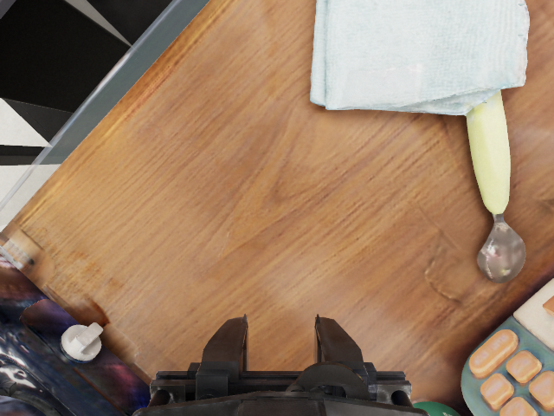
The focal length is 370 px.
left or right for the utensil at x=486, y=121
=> Hmm, right.
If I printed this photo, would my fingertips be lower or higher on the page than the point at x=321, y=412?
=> In the photo, the fingertips appear higher than the point at x=321, y=412.
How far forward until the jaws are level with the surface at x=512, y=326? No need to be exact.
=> That'd be 3in.
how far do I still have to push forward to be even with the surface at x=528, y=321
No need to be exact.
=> Estimated 2in.
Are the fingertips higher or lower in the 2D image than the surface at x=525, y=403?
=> The fingertips are higher in the 2D image.
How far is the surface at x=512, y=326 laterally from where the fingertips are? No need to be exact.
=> Should be 6in right.
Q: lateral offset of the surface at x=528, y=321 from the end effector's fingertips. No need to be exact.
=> It's 7in right.
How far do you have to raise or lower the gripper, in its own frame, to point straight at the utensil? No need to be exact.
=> Looks like 5in up.
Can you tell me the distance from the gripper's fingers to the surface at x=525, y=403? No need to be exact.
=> I'd put it at 6in.
